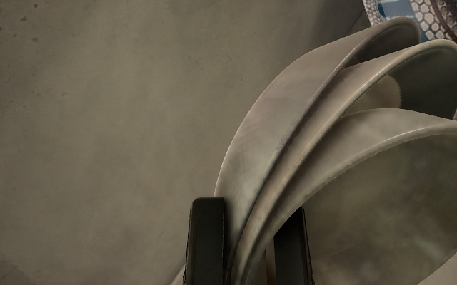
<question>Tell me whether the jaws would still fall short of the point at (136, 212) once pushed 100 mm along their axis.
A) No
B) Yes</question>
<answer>B</answer>
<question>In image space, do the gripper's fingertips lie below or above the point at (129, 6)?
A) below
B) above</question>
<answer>A</answer>
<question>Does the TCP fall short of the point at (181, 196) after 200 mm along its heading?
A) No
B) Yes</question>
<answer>B</answer>
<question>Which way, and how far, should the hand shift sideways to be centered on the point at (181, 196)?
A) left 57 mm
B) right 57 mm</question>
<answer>A</answer>
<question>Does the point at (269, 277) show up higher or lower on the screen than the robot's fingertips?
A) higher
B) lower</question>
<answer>B</answer>
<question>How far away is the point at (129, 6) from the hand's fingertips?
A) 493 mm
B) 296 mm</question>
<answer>B</answer>
